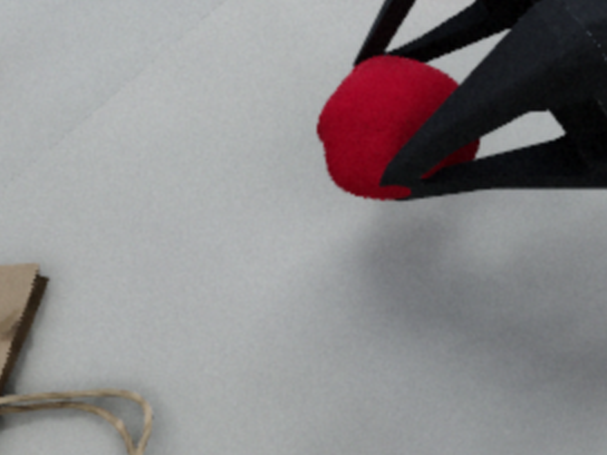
Seen from the camera, the red plush toy at pixel (358,163) lies at a depth of 14.8cm.
From where the picture was taken, the spot at (204,418) is about 21.1cm away.
Comparing how far the spot at (521,56) and the spot at (159,355) are from the camera, the nearer is the spot at (521,56).
